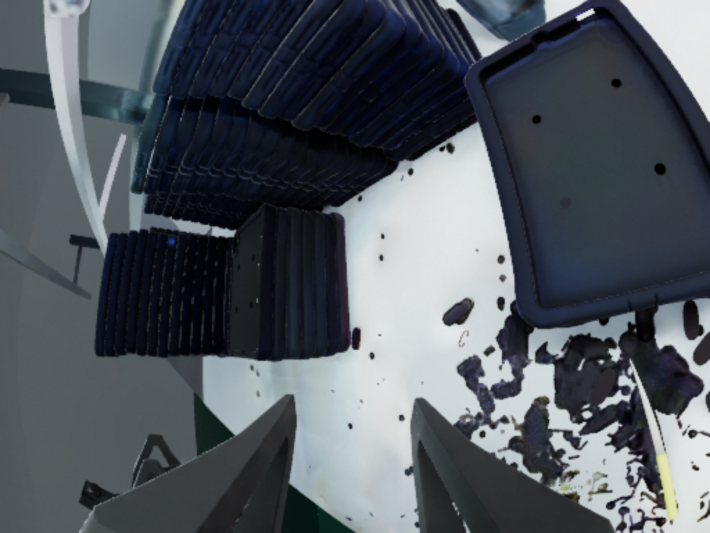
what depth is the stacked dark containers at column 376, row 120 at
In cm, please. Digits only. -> 29.6
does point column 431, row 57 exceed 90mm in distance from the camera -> Yes.
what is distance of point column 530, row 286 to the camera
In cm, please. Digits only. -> 16.0
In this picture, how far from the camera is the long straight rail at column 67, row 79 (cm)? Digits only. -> 19.8
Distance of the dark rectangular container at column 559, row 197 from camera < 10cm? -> No.
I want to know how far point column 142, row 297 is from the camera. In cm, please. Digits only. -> 41.4
